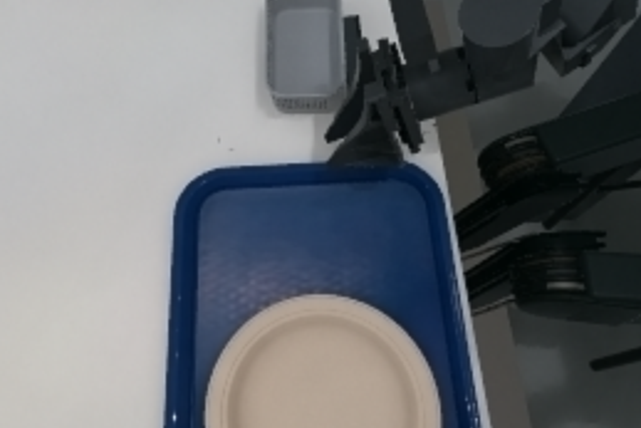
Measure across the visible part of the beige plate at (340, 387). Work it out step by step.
True size ≈ 22.3 cm
Edge pixels: (205, 420), (440, 420)
Size in pixels = 440 - 205 = 235 px
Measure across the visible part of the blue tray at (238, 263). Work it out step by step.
True size ≈ 30.4 cm
Edge pixels: (166, 381), (472, 371)
Size in pixels = sqrt((472 - 166)^2 + (381 - 371)^2) = 306 px
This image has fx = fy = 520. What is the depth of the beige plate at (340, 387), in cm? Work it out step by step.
Depth = focal length * true size / size in pixels = 520 * 22.3 / 235 = 49.3 cm
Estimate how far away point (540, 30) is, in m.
0.41
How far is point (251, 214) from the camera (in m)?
0.60
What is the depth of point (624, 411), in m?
1.19
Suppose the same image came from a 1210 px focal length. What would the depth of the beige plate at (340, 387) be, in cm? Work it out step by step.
Depth = focal length * true size / size in pixels = 1210 * 22.3 / 235 = 114.8 cm
